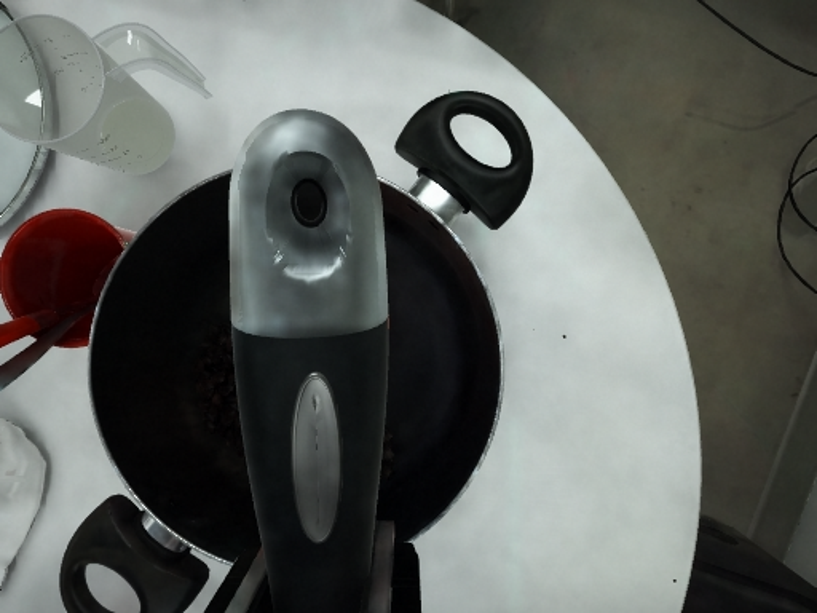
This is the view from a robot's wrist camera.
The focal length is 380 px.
Centering the claw on the red handled utensil at [7, 337] means moving it 21.8 centimeters left and 4.5 centimeters up.
Projected onto the approach axis, the distance from the fingertips to the clear measuring cup at [82, 120] comes to 21.5 centimeters.
Seen from the wrist camera, the dark beans at [227, 412] are offset from the fingertips by 12.3 centimeters left.
Along its own axes, the gripper should go toward the clear measuring cup at [82, 120] by 24.6 centimeters left and 20.8 centimeters up.
Measured along the approach axis, the fingertips are short of the dark beans at [227, 412] by 18.7 centimeters.
Measured along the approach axis, the fingertips are short of the red handled utensil at [7, 337] by 11.6 centimeters.
